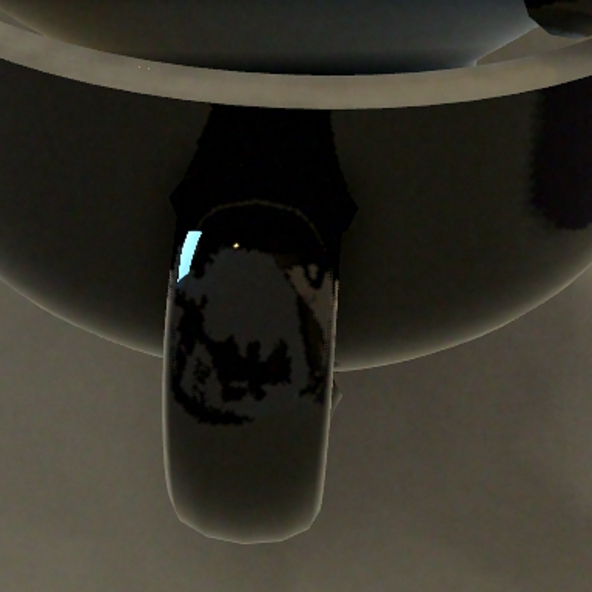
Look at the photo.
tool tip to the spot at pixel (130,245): 7.7 centimeters
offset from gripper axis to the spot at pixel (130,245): 1.9 centimeters to the left and 2.4 centimeters down
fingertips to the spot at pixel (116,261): 7.9 centimeters
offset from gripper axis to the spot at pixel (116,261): 2.0 centimeters to the left and 2.6 centimeters down
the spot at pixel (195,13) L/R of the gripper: Left
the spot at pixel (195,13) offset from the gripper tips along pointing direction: 7.4 centimeters
